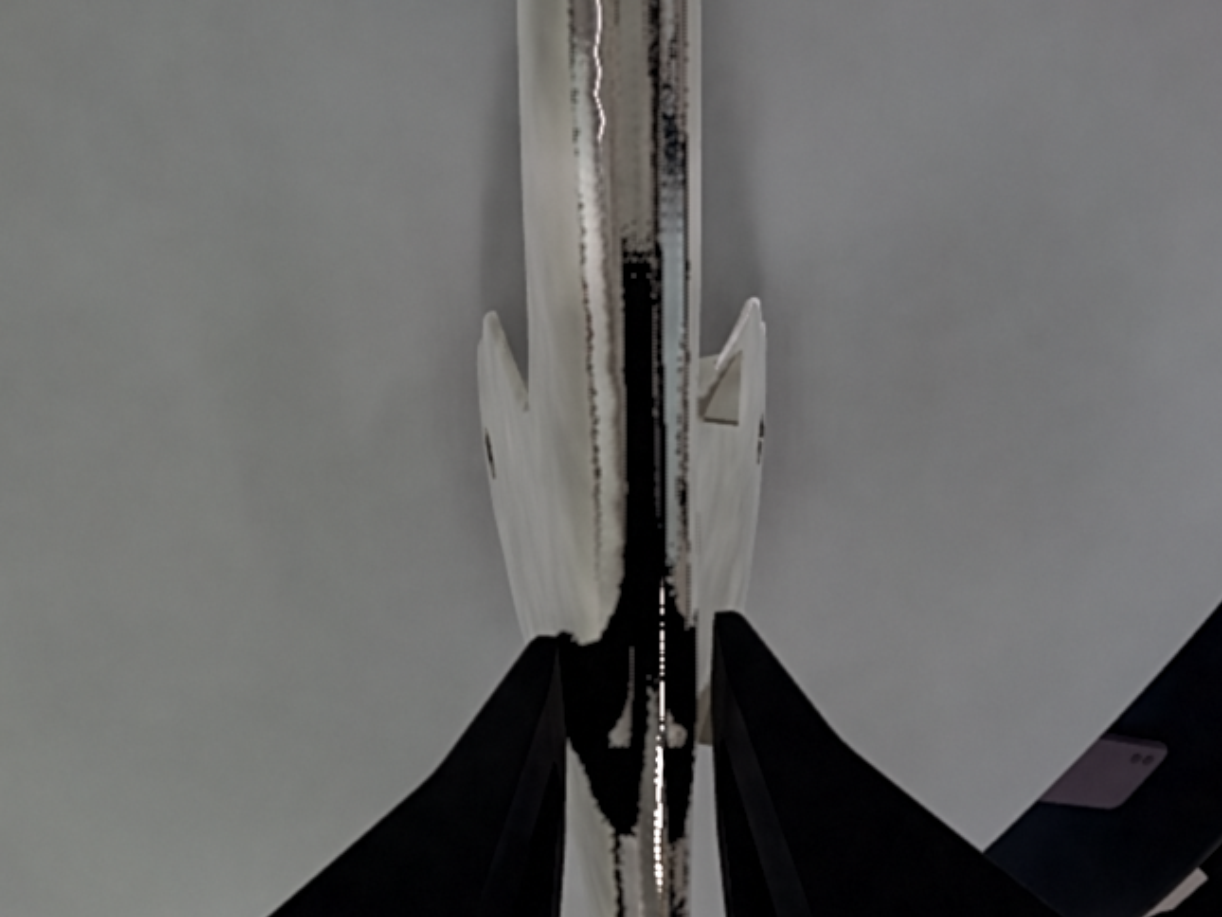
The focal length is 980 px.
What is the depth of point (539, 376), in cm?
8.9
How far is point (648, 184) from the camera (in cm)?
6.4
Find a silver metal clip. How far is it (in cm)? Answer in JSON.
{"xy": [611, 449], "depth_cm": 7.6}
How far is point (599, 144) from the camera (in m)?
0.064
